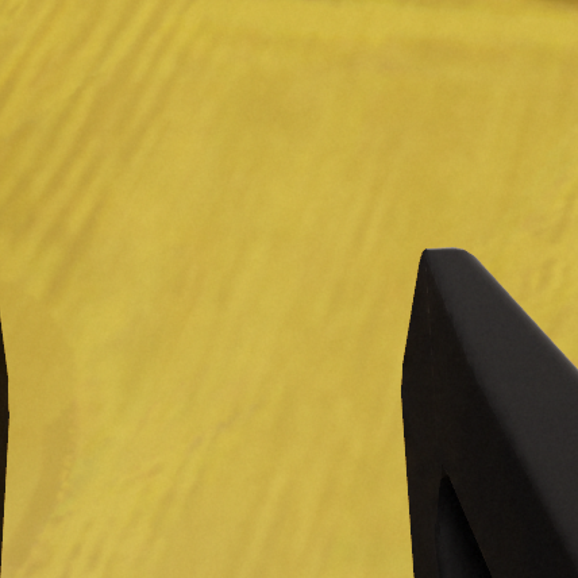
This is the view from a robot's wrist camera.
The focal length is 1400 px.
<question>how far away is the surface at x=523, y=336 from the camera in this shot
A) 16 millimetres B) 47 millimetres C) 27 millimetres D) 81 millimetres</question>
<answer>D</answer>
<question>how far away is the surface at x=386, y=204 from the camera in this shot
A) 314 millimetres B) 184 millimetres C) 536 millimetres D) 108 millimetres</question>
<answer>A</answer>
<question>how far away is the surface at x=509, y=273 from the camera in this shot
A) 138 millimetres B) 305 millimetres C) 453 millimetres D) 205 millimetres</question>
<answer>B</answer>
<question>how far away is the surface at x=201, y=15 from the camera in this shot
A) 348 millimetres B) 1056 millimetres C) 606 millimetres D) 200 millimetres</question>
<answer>A</answer>
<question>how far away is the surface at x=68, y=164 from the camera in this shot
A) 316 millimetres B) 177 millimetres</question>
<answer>A</answer>
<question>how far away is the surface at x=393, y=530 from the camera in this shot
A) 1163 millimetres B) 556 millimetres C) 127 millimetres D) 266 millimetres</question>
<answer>D</answer>
